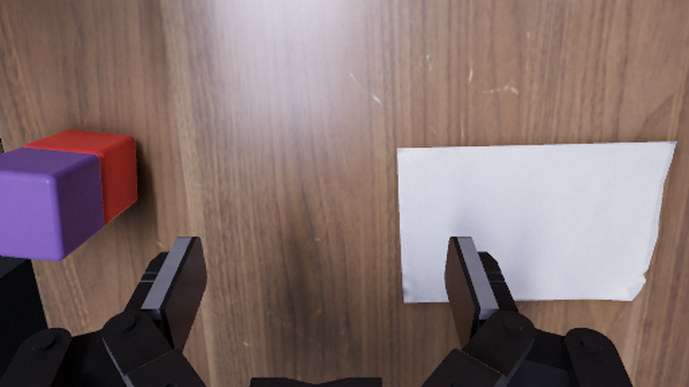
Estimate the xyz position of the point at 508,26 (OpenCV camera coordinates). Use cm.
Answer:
(8.8, -9.0, 26.4)

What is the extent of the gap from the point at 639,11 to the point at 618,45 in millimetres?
19

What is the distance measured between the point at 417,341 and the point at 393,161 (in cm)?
12.7

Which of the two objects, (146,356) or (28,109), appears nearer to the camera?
(146,356)

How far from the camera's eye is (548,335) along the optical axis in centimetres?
13.3

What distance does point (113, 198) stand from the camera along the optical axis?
0.269 meters

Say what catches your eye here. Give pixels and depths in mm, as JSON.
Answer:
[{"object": "white paper", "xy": [573, 190], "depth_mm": 291}]

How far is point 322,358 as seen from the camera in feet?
1.108

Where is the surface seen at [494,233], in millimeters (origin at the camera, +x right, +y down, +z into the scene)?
(92, 24, 302)

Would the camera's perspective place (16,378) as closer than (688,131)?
Yes

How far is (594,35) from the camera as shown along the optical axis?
264 mm

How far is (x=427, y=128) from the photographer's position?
0.929ft

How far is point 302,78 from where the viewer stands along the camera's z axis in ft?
0.907

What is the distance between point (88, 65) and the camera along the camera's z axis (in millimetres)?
278

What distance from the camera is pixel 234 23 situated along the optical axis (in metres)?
0.268

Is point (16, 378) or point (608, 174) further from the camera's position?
point (608, 174)

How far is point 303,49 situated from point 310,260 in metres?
0.129

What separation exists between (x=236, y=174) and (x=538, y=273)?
0.648ft
